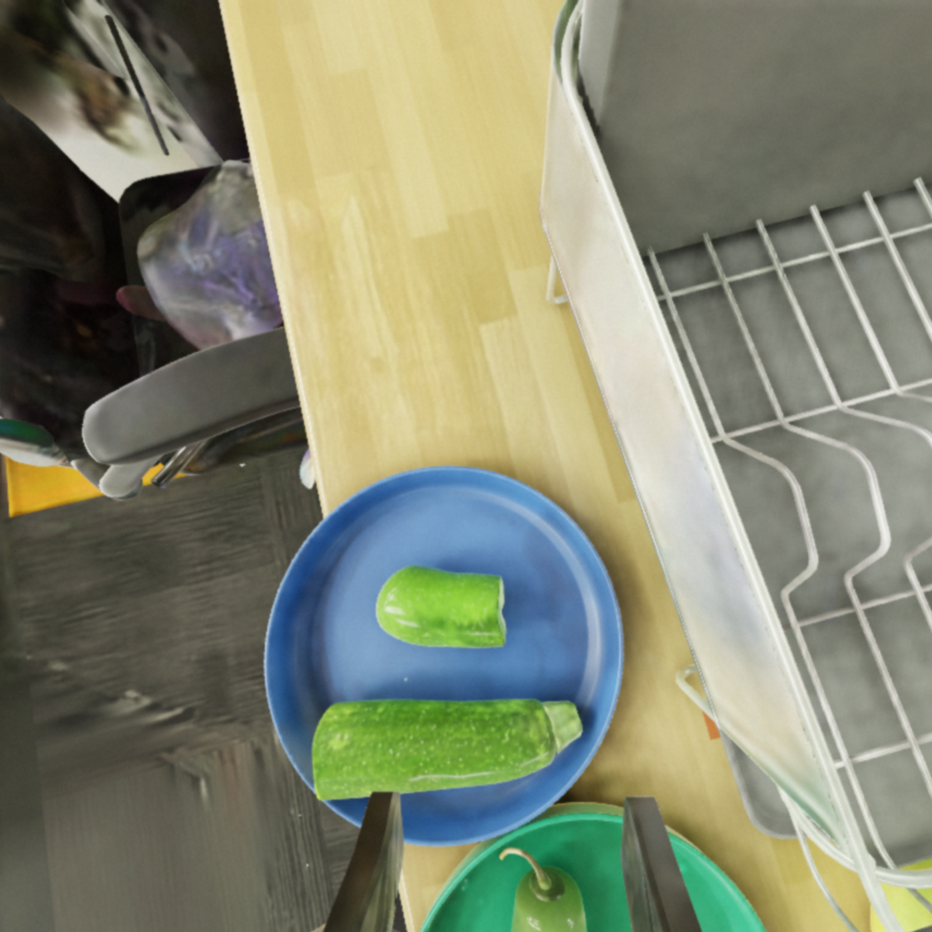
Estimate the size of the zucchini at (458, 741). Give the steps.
Physical size ~ 12.7 cm
Opposite edges: (311, 752), (581, 732)
Apparent size = sqrt((581 - 311)**2 + (752 - 732)**2) = 271 px
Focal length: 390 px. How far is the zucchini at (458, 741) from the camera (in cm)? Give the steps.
Depth = focal length * physical size / apparent size = 390 * 12.7 / 271 = 18.3 cm
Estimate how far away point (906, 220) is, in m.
0.221
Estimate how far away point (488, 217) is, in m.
0.262
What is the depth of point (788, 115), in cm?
14.7
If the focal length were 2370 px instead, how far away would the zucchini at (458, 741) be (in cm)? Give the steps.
Depth = focal length * physical size / apparent size = 2370 * 12.7 / 271 = 111.1 cm
